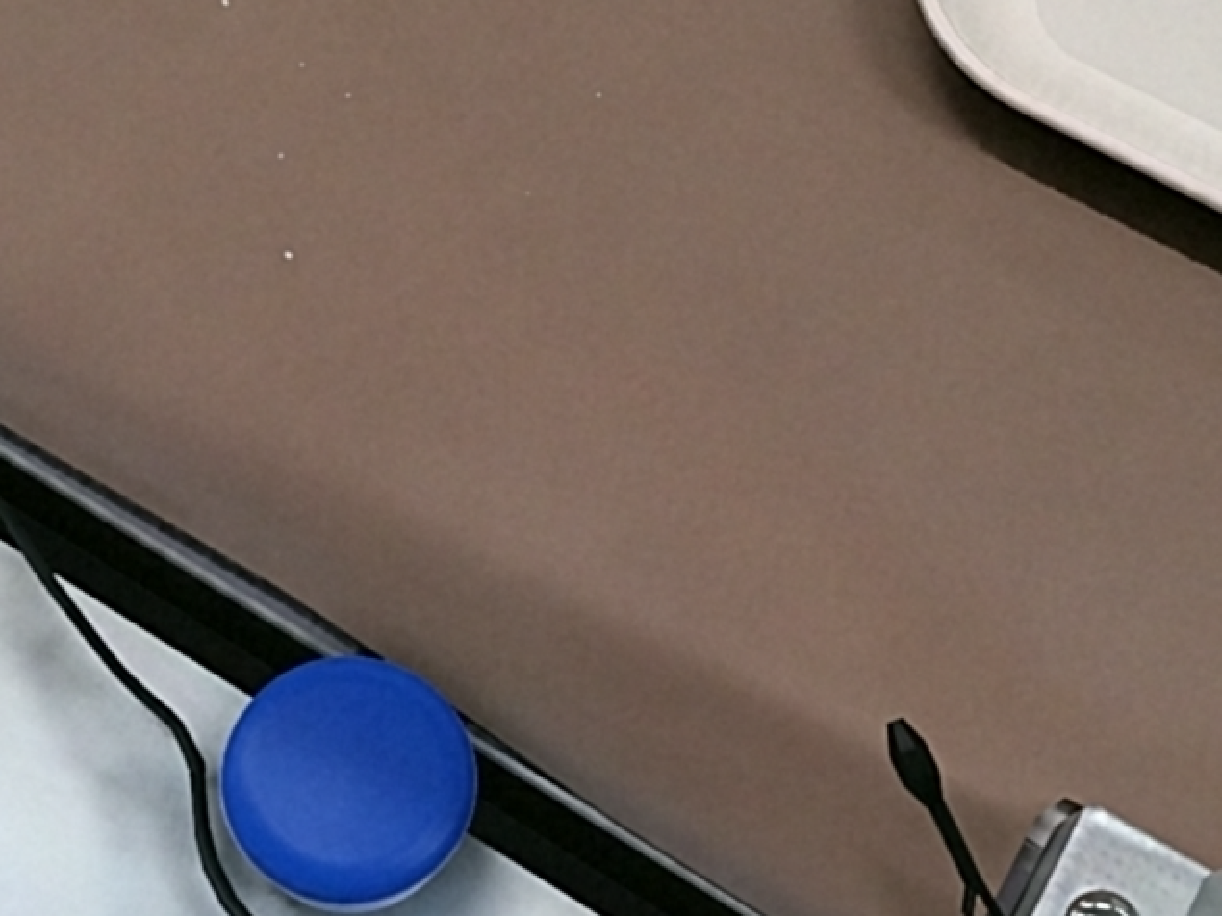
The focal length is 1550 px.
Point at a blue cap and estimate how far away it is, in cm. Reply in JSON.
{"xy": [355, 737], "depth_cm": 23.4}
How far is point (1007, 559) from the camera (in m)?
0.263
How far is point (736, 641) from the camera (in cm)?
25.6
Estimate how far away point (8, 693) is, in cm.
25.8
